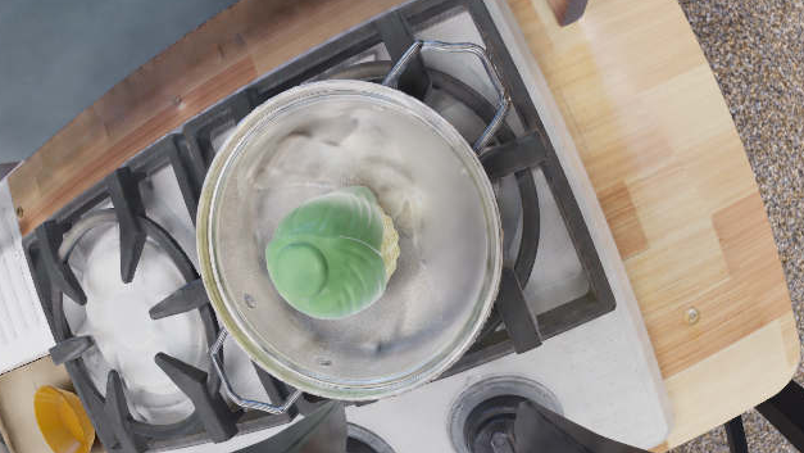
How far forward, along the gripper's axis, is the spot at pixel (699,128) from the tips of the jaws (cm)?
Answer:
That'd be 10.3cm.
Please find the distance between the spot at pixel (759,362) and the gripper's fingertips. [cm]
Answer:
17.0cm, roughly.
The spot at pixel (699,128) right of the gripper? Write 1 for yes and 0 for no.
Answer:
1
Q: Based on the wrist camera image, which vertical direction must the end effector shift to point directly at the spot at pixel (699,128)?
Answer:
It's up.
